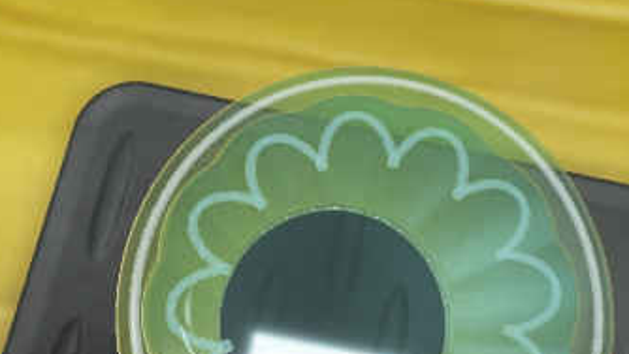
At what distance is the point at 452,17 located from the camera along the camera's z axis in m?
0.264

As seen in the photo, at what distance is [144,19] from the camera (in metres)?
0.262

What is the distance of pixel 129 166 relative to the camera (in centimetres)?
24.5

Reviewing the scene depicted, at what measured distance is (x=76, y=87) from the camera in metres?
0.256

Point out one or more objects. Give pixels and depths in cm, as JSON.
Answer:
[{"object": "clear beer glass", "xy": [392, 249], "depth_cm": 10.5}]

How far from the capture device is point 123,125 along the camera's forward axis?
0.249 metres

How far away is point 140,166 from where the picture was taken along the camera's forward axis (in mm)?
246

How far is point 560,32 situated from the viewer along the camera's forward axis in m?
0.263

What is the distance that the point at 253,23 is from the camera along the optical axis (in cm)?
26.2
